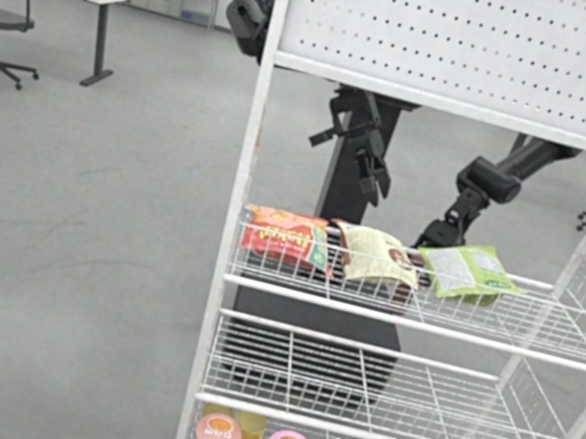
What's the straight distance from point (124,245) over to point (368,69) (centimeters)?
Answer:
About 193cm.
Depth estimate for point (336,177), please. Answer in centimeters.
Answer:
About 169cm.
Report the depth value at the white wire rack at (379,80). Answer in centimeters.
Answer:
About 65cm.
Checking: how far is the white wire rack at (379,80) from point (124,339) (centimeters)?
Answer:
About 149cm.
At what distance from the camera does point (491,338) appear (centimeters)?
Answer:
About 246cm.
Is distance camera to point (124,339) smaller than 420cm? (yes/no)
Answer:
Yes.
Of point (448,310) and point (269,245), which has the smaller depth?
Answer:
Point (269,245).
